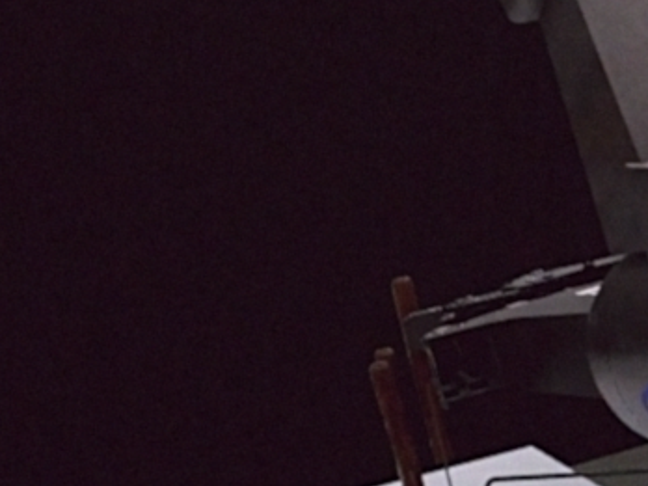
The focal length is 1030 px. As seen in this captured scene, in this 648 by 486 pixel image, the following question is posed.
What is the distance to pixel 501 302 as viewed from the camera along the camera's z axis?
0.475 meters

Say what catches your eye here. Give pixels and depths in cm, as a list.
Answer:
- wooden handled utensil [405,293]: 51.5 cm

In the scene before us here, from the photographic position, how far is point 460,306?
48.6 cm

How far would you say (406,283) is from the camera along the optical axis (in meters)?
0.516

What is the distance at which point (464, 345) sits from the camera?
0.353 m

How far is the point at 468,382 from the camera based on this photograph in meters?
0.356

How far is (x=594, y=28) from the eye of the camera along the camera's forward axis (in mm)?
254

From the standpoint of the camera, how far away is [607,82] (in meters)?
0.252
